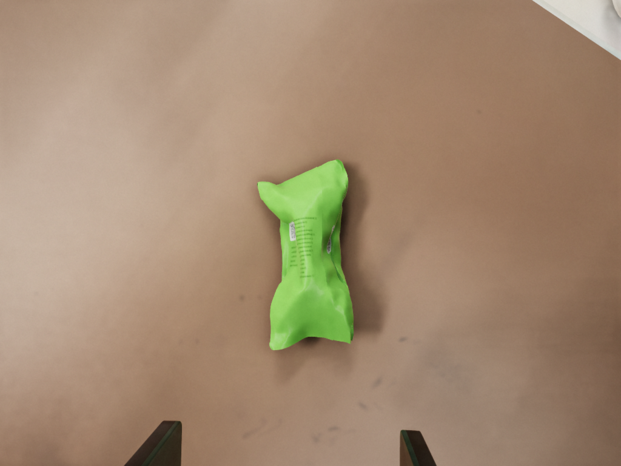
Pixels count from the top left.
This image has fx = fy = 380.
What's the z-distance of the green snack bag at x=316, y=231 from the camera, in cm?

24.8 cm.

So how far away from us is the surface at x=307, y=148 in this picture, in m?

0.286 m.

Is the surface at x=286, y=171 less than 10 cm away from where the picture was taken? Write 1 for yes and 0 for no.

0

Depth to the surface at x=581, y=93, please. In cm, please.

28.5 cm.

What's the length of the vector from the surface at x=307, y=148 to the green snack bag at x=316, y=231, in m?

0.073 m.

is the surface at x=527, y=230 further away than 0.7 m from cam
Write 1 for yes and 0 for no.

0

